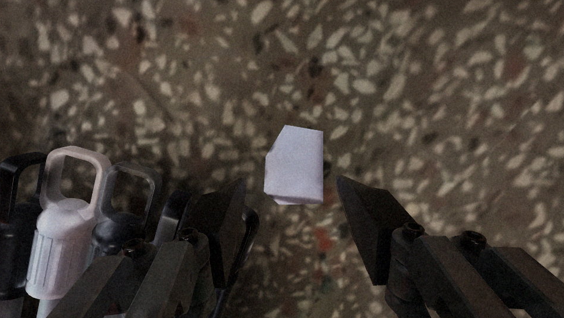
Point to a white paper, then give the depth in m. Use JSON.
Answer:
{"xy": [305, 182], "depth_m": 0.154}

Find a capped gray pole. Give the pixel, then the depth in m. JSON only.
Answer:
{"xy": [112, 239], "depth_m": 0.138}

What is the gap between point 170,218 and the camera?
133mm

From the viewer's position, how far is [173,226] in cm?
13.4

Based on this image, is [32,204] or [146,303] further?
[32,204]

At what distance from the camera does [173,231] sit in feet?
0.44

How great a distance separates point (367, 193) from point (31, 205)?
0.18 meters

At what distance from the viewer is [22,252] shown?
5.61 inches

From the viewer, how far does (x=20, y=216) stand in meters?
0.14

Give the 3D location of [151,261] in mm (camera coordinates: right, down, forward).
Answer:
(-33, 26, 67)

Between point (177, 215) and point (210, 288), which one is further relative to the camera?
point (177, 215)

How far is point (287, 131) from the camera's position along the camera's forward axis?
15.1cm

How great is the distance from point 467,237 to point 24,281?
8.51 inches

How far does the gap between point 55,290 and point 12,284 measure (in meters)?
0.03

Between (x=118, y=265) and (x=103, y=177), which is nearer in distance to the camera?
(x=118, y=265)

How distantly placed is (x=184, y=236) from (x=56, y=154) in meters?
0.11

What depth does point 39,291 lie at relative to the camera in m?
0.14

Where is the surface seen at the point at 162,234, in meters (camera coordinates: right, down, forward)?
(-0.061, 0.038, 0.135)

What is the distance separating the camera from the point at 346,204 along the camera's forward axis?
11.7cm
